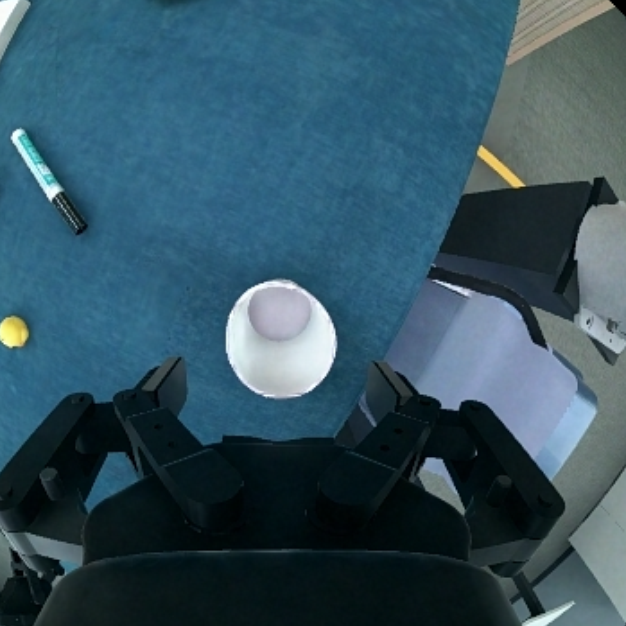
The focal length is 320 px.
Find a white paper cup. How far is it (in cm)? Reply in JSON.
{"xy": [262, 327], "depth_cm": 26.7}
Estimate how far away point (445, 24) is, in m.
0.187
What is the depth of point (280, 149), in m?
0.233
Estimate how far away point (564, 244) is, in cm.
25.2
